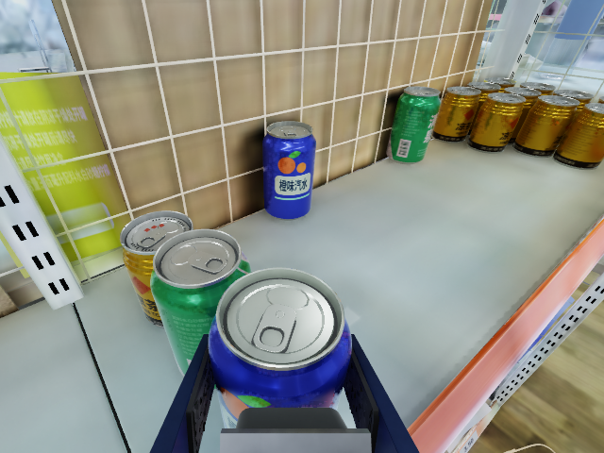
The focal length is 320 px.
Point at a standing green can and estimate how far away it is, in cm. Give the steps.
Position in the image: (411, 140)
Endpoints: (393, 120), (432, 129)
Size in pixels = sqrt((432 - 393)^2 + (129 - 120)^2) = 40 px
Real size ≈ 6.5 cm
Depth = focal length * real size / size in pixels = 320 * 6.5 / 40 = 52.0 cm
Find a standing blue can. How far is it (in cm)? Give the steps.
Position in the image: (282, 194)
Endpoints: (289, 121), (289, 220)
Size in pixels = 220 - 121 = 99 px
Real size ≈ 12.6 cm
Depth = focal length * real size / size in pixels = 320 * 12.6 / 99 = 40.7 cm
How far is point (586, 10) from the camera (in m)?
0.659
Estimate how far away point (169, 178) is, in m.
0.366
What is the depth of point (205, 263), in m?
0.200
